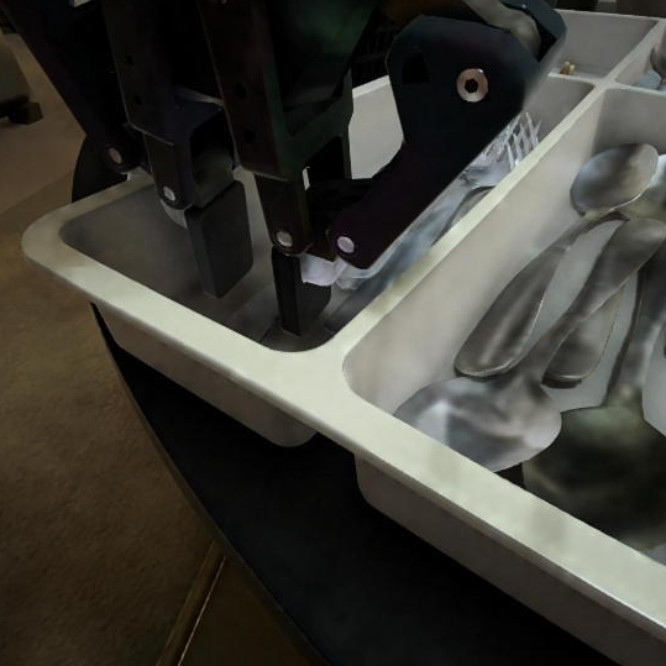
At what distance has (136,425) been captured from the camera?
1.027 meters

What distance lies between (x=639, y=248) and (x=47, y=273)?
8.35 inches

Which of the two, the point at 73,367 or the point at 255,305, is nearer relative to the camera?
the point at 255,305

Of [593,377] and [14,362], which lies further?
[14,362]

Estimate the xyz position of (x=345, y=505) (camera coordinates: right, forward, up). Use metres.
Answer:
(0.003, 0.127, -0.044)

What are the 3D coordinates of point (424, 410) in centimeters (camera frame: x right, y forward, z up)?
(2.5, 14.1, -2.2)

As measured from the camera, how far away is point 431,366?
0.150 metres

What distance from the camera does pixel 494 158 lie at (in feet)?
0.908

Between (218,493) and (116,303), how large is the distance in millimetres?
54

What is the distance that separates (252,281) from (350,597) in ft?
0.386

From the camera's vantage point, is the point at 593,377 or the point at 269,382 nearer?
the point at 269,382

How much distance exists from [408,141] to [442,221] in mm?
132

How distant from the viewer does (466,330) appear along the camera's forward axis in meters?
0.169

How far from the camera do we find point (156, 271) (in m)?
0.169

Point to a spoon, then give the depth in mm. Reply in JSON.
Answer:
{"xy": [522, 418], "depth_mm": 142}

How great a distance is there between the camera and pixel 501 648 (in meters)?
0.106

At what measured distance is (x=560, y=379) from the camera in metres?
0.153

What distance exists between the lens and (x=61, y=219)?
0.453ft
